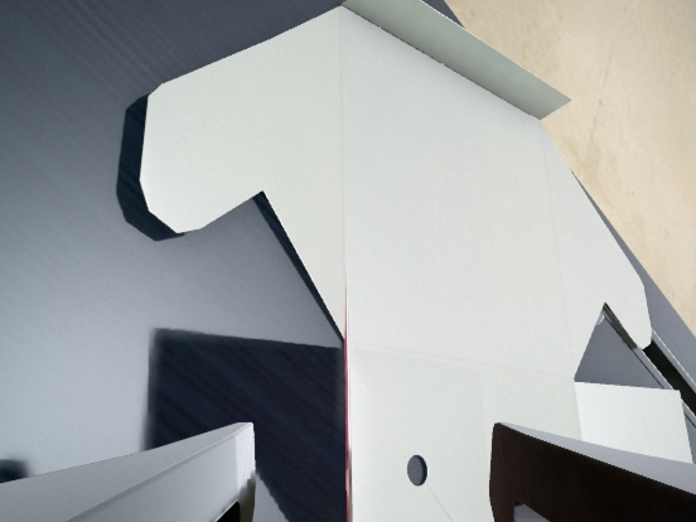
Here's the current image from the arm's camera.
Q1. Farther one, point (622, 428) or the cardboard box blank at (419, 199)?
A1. point (622, 428)

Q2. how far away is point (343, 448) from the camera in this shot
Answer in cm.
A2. 19.7cm

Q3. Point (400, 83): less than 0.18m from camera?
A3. no

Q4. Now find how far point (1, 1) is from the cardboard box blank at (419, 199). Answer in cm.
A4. 15.6cm

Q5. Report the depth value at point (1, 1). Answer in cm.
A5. 16.5cm

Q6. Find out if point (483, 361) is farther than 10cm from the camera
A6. yes

